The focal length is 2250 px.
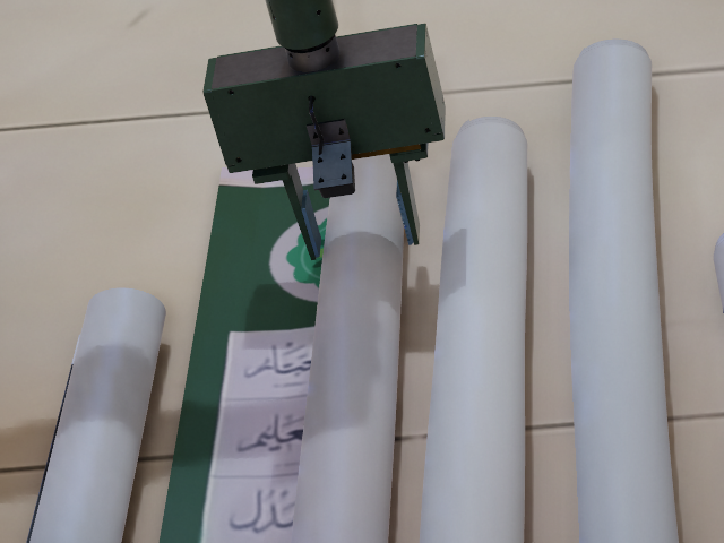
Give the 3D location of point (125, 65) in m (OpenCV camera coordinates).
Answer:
(-0.199, -0.173, 1.888)

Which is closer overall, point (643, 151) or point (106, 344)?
point (106, 344)

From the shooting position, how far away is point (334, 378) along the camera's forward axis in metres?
1.492

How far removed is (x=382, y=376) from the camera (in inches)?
59.03

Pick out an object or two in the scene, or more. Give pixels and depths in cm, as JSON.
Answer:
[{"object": "white banner roll", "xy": [474, 453], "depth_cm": 141.5}]

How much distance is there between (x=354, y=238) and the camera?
5.282 feet

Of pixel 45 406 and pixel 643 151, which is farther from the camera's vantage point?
pixel 643 151

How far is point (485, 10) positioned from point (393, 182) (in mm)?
296

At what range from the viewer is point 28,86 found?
1.874 m

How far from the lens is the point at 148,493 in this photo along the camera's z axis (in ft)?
4.852

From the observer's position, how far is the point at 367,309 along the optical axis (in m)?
1.547

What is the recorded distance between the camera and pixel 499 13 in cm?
190.5

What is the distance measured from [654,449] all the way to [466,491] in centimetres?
12.3

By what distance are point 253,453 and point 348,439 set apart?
8.4cm

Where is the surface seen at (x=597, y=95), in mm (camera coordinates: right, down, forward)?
(180, -134, 1718)

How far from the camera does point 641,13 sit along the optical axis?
1.888m

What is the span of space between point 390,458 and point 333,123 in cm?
24.2
